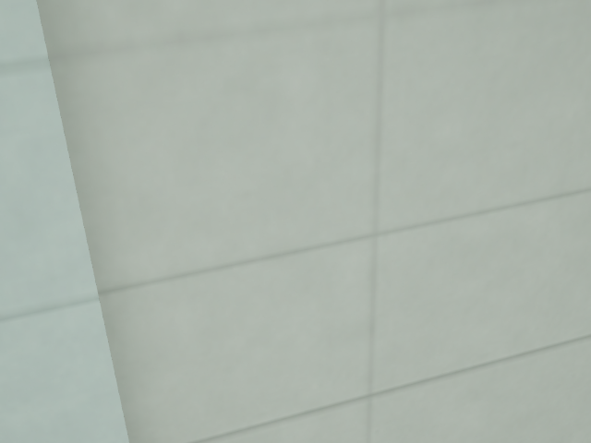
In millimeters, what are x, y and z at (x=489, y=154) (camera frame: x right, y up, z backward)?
(263, 90, -1001)

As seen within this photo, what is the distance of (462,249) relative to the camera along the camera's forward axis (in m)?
1.07

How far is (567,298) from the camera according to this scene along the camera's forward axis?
1199mm

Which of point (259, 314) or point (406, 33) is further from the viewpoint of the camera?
point (259, 314)

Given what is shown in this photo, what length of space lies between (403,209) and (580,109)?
0.28 m

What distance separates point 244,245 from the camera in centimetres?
94.6

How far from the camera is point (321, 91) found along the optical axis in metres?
0.87

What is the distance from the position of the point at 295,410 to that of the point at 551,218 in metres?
0.48

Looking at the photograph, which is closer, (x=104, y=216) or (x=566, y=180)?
(x=104, y=216)

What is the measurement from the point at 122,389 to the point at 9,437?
0.506ft

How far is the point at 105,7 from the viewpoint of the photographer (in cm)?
74.8

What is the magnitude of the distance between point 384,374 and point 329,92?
48.5 centimetres

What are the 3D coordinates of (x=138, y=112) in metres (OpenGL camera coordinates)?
(-0.173, 0.120, -0.813)

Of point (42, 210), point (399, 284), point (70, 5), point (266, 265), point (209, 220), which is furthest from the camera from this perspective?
point (399, 284)

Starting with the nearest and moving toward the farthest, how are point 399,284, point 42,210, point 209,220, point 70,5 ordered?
1. point 70,5
2. point 42,210
3. point 209,220
4. point 399,284

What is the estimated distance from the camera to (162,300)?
0.95 m

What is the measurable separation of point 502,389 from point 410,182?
0.48m

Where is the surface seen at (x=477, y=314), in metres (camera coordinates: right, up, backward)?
(0.283, -0.144, -1.149)

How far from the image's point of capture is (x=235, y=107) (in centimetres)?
84.8

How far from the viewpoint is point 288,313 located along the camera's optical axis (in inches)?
40.35

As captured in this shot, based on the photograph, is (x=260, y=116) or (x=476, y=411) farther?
(x=476, y=411)

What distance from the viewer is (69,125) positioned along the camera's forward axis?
79.6 centimetres

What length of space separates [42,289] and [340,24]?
1.526 ft
